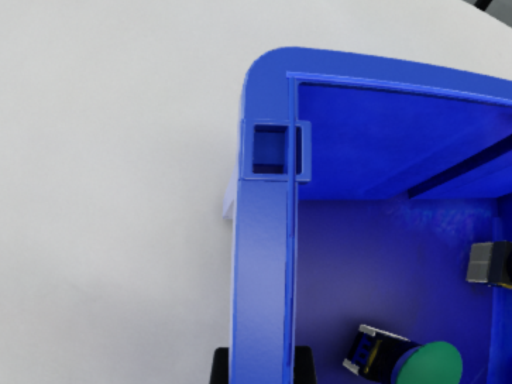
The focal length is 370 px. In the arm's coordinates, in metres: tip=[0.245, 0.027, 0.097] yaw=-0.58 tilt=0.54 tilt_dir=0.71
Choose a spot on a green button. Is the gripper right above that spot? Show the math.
Green button: at (380, 352)
Spot straight below the gripper: (232, 308)
Offset right in the picture ≈ 0.081 m
Offset up in the picture ≈ -0.023 m
Picture right, in the arm's axes = (cos(yaw), sin(yaw)) = (cos(-0.58), sin(-0.58)) = (0.836, -0.548)
Picture up, in the arm's axes = (-sin(yaw), cos(yaw)) = (0.548, 0.836)
Move = offset right · picture right + offset up · picture up = 0.081 · (0.836, -0.548) + (-0.023) · (0.548, 0.836) = (0.055, -0.064) m
Target = tip + move = (0.245, 0.027) + (0.055, -0.064) = (0.300, -0.037) m
Length of the move = √(0.055² + (-0.064)²) = 0.084 m
Lined up (within 0.02 m)? 0.084 ≥ 0.02, so no
